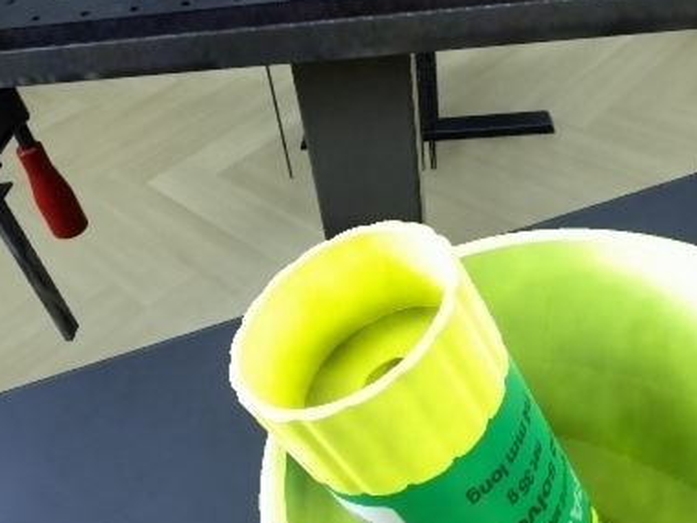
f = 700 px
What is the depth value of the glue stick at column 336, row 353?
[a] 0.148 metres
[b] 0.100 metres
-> b
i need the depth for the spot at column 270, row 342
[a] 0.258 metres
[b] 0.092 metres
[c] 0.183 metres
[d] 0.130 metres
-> b
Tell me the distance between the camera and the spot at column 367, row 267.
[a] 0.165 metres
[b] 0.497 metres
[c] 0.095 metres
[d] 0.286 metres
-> c
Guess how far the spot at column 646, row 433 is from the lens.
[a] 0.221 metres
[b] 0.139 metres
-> b
